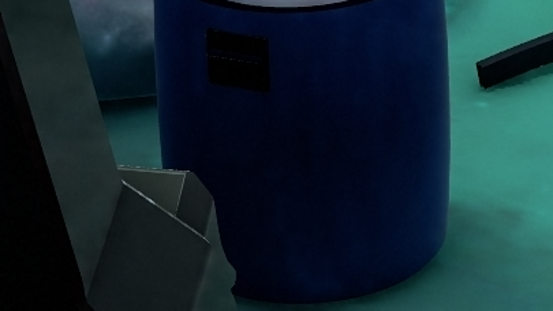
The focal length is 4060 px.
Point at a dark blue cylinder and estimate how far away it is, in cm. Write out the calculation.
Pixel: (258, 94)
Edge pixels: (157, 105), (448, 92)
Size in the image = √((448 - 157)² + (105 - 92)²) = 291 px
True size ≈ 8.6 cm
Distance = focal length · true size / size in the image = 4060 · 8.6 / 291 = 120.0 cm
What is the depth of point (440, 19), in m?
1.20
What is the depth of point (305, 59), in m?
1.17
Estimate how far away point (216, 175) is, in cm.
118.9
